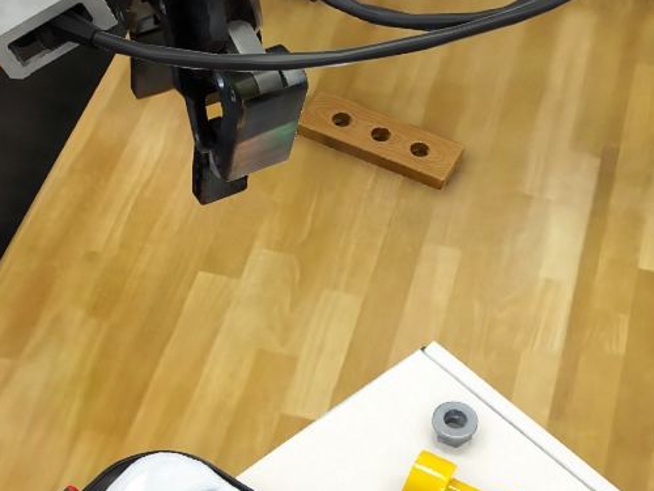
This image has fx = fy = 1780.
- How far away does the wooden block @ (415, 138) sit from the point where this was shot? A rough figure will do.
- Roughly 49 in.
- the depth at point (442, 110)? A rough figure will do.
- Roughly 50 in.
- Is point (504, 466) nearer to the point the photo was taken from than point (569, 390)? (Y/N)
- Y.
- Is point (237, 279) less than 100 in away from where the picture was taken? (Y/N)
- Y.
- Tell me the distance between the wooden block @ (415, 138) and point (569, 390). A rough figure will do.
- Roughly 9 in.
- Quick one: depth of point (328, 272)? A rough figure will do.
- Roughly 46 in.
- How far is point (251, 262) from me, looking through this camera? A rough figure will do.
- Roughly 46 in.
